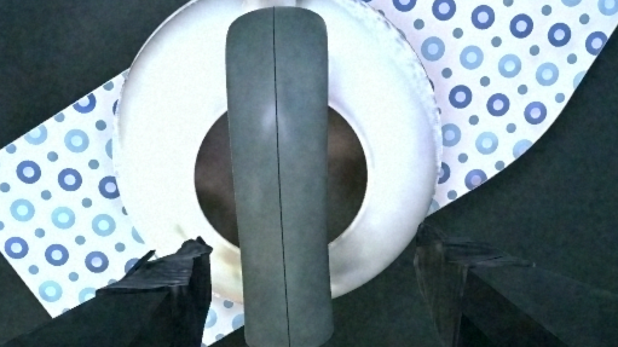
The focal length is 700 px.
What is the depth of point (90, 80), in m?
0.305
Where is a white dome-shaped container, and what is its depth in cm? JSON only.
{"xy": [248, 93], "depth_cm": 16.1}
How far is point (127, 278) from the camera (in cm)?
12.1
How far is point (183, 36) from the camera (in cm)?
22.4
